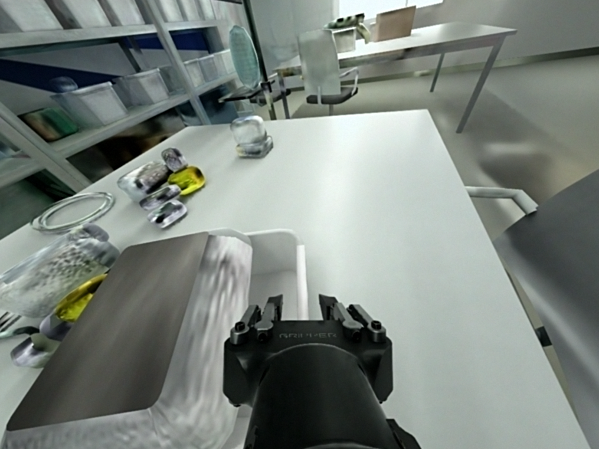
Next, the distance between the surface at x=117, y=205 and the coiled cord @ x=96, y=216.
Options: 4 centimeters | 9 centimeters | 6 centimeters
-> 6 centimeters
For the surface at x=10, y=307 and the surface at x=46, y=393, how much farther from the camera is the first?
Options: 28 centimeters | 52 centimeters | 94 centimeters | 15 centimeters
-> 15 centimeters
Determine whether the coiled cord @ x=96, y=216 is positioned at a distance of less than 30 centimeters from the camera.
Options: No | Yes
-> No
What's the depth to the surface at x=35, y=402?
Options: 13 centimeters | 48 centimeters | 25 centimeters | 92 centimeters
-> 13 centimeters
